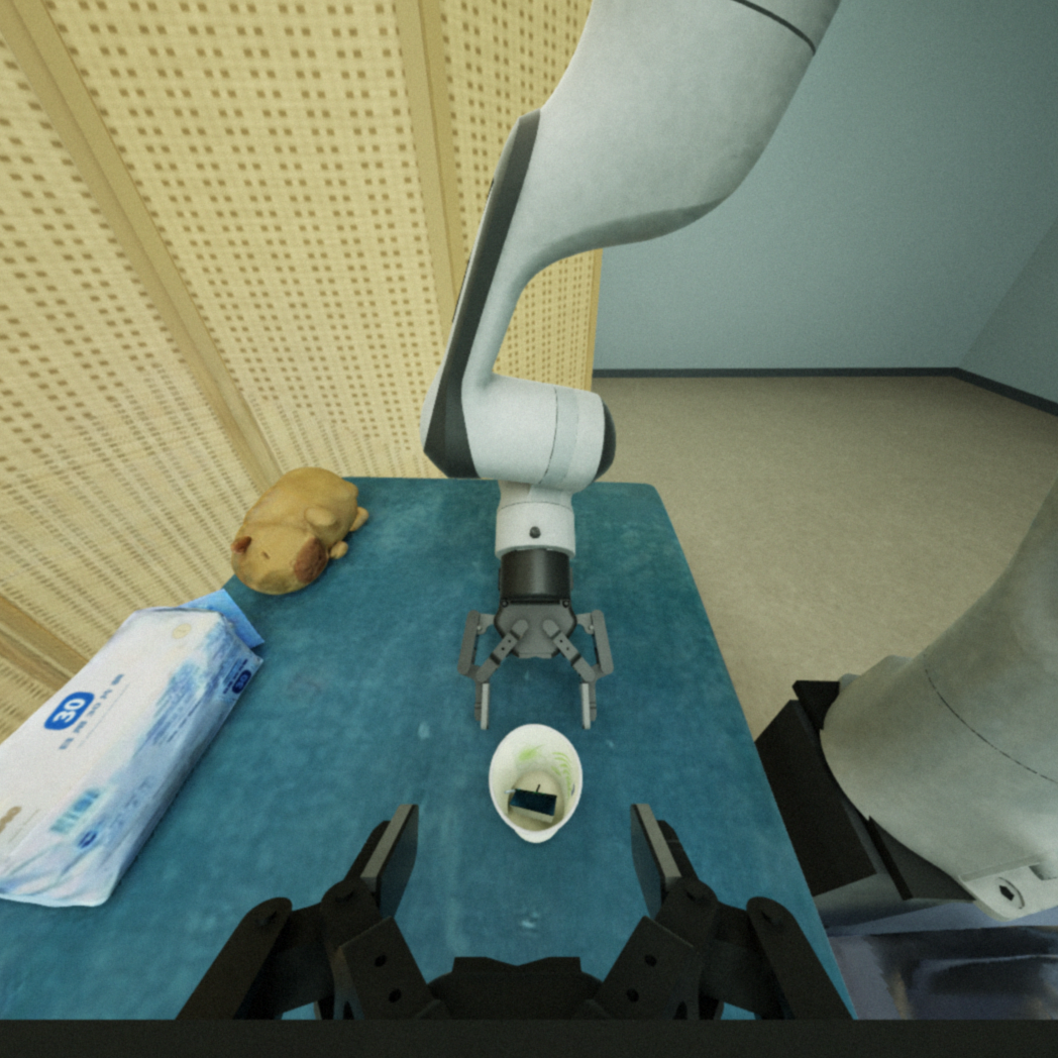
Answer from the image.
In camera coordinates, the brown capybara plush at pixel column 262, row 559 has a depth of 0.484 m.
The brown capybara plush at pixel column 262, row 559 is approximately 0.127 m in width.
